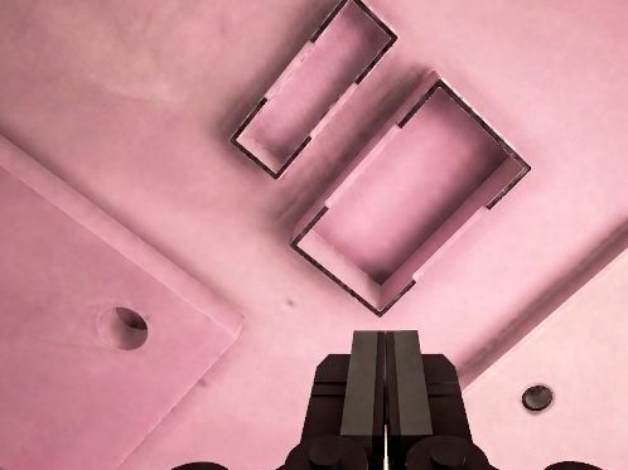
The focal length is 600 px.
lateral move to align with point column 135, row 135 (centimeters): left: 7.8
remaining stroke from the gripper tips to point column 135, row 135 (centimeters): 8.5
